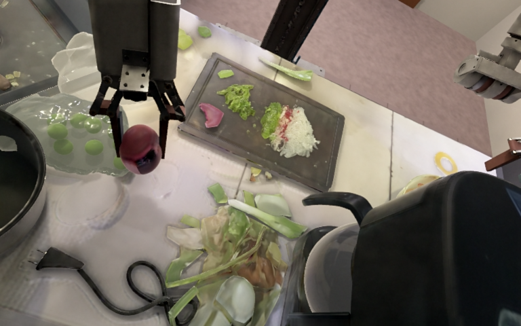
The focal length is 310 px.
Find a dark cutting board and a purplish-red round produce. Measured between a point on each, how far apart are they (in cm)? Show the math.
Dark cutting board: pixel (245, 149), depth ≈ 57.2 cm
Purplish-red round produce: pixel (141, 139), depth ≈ 39.4 cm
Difference in the image plane ≈ 12.6 cm
Depth difference = 57.2 - 39.4 = 17.8 cm
Total distance = sqrt(difference in the image plane^2 + depth difference^2) = sqrt(12.6^2 + 17.8^2) = 21.8 cm
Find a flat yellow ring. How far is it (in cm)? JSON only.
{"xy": [437, 157], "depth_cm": 75.7}
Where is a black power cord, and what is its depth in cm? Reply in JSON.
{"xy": [57, 259], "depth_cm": 40.2}
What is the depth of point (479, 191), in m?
0.280
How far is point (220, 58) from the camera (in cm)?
64.3
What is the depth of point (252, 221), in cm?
52.2
